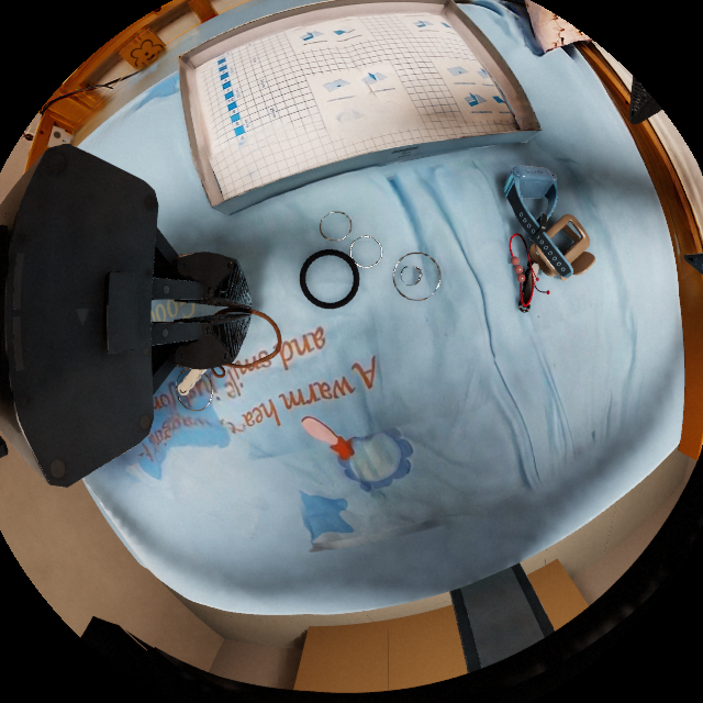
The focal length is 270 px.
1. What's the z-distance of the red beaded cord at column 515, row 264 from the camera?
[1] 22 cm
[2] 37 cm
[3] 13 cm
1
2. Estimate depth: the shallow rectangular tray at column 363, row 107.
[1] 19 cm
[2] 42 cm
1
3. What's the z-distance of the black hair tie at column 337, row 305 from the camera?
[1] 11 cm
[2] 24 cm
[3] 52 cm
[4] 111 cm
2
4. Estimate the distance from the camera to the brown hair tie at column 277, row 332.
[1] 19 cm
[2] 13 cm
1
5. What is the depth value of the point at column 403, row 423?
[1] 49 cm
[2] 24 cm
2
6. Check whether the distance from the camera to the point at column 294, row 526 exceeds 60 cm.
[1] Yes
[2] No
2
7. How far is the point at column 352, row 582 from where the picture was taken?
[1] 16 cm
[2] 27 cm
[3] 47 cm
2
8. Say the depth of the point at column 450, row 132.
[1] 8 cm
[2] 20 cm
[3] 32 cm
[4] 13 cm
2
